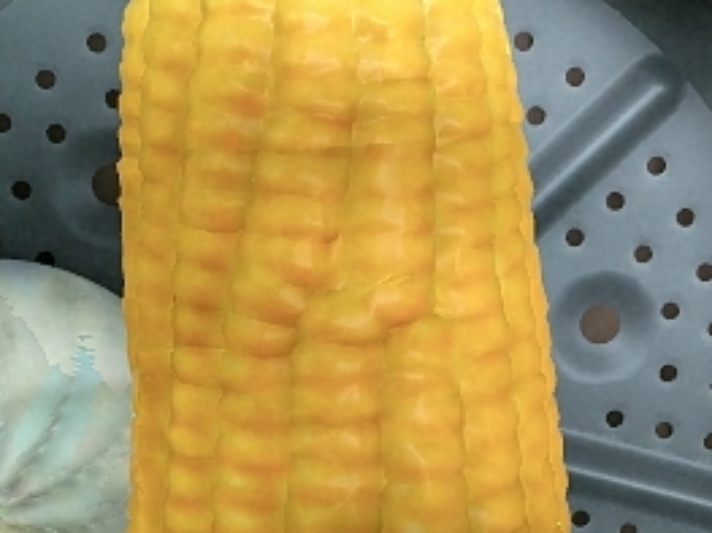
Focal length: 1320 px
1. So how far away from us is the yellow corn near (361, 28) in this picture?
0.119 m
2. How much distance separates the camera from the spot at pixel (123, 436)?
0.262 m
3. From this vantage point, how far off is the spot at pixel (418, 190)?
0.120 m
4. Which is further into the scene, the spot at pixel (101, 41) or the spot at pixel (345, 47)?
the spot at pixel (101, 41)
